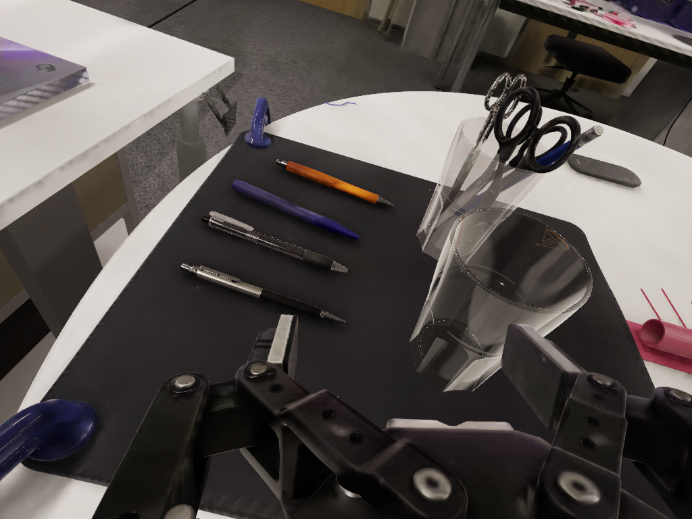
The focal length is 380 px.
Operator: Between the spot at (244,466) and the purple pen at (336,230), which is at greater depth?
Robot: the purple pen at (336,230)
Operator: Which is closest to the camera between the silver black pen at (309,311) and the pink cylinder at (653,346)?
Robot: the silver black pen
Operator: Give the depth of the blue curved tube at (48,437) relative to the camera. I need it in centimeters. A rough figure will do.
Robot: 19 cm
